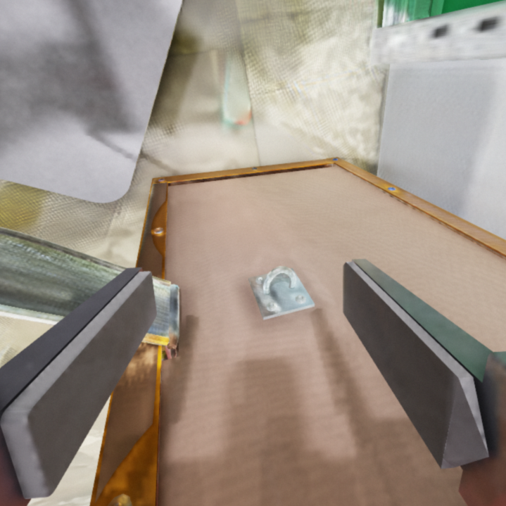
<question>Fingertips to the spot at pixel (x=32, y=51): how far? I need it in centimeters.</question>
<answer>about 26.7 cm</answer>
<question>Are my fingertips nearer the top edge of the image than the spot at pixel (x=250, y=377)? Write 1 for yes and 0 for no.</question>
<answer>1</answer>
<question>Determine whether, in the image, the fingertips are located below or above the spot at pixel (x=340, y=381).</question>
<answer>above</answer>
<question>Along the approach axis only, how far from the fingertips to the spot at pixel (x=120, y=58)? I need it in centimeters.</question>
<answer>about 18.5 cm</answer>
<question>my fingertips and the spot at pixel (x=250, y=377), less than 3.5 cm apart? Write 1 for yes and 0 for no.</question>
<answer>0</answer>
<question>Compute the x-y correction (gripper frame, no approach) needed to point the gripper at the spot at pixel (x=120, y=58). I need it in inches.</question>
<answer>left: 4.2 in and up: 4.8 in</answer>
